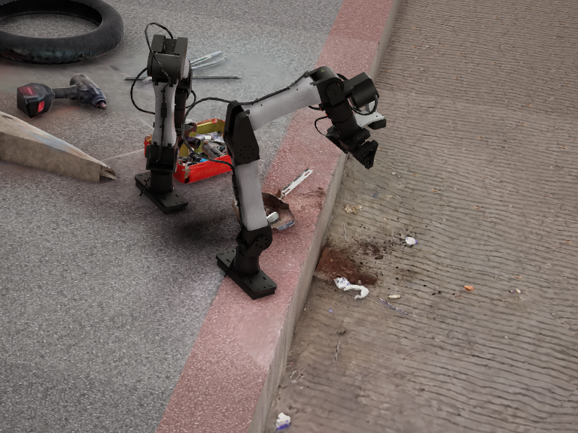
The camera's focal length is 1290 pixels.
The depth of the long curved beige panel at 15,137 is 3.71 m.
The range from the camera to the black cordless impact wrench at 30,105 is 3.94 m.
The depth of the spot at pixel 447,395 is 3.27 m.
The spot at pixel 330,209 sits 3.86 m from the camera.
